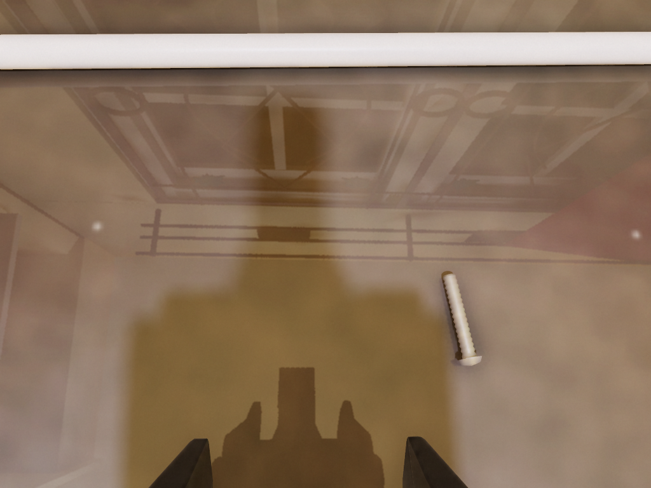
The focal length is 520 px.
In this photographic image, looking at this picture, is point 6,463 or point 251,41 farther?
point 251,41

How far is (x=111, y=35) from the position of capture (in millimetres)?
191

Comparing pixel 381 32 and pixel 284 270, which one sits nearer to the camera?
pixel 284 270

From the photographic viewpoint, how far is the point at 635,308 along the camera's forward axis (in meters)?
0.188

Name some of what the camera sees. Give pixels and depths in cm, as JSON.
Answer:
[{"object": "off-white bolt", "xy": [464, 342], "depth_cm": 17.6}, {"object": "white rod", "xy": [25, 54], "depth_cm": 18.8}]

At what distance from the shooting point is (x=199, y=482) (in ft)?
0.307

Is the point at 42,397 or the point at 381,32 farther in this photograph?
the point at 381,32

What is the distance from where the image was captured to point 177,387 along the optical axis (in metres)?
0.173

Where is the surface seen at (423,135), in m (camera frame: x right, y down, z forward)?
(0.037, -0.042, 0.200)

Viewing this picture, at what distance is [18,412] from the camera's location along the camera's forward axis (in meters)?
0.169

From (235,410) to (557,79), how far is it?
17.6cm

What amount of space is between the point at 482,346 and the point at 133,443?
12.0 cm

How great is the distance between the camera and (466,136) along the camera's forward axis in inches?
7.92

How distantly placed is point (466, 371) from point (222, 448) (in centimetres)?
8.5

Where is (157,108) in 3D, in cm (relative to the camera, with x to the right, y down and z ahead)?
(-6.3, -5.1, 19.7)

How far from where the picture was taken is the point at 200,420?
17.1cm

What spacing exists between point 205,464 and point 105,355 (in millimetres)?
91

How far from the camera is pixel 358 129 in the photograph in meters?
0.200
